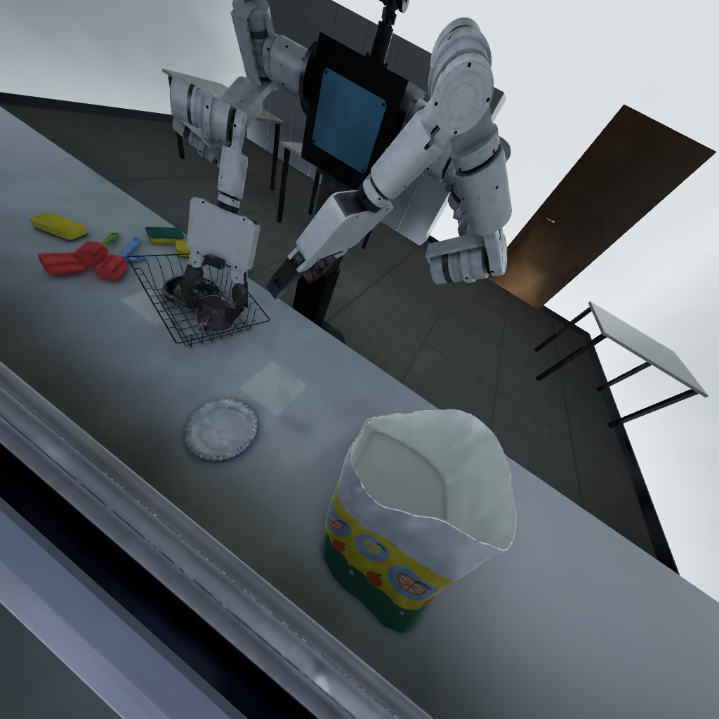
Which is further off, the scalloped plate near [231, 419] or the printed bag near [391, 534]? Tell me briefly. That's the scalloped plate.
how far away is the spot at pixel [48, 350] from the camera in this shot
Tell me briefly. Depth: 23.1in.
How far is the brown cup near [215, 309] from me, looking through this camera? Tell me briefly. 27.7in.
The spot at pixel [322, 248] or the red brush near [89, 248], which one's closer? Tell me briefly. The spot at pixel [322, 248] is the nearer one.
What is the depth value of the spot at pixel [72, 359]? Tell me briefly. Looks like 23.3in.
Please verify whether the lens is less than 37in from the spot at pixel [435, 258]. Yes
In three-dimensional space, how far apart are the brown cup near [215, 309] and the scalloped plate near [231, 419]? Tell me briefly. Approximately 12.3in.
